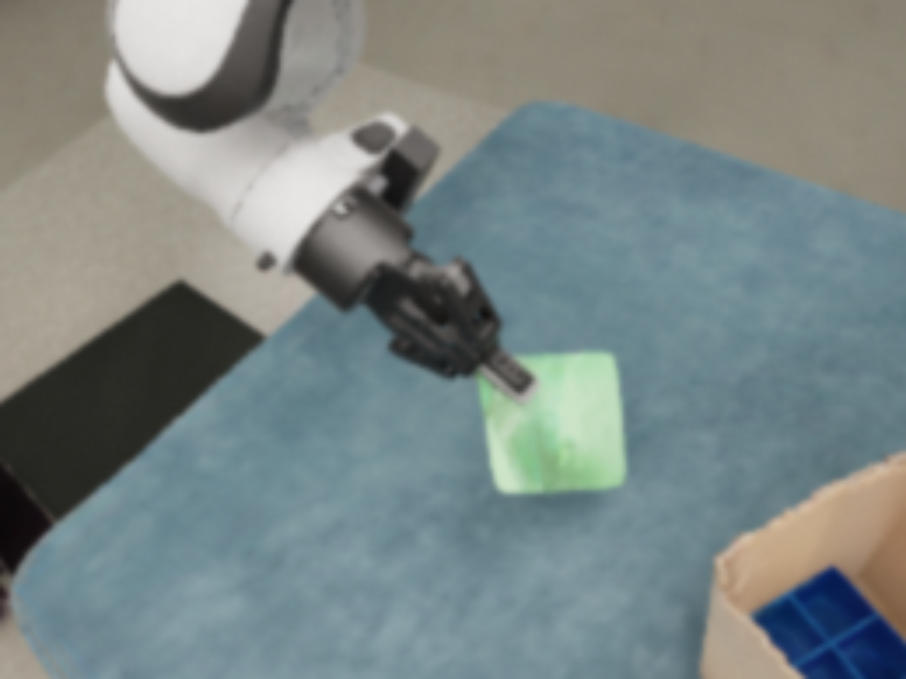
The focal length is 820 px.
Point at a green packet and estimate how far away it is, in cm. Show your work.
Location: (568, 400)
Edge pixels: (546, 353), (556, 489)
Size in pixels = √((556 - 546)² + (489 - 353)²) = 136 px
True size ≈ 8.8 cm
Distance = focal length × true size / size in pixels = 820 × 8.8 / 136 = 53.1 cm
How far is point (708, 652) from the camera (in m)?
0.464
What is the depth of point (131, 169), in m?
2.318
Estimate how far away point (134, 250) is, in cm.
208.1
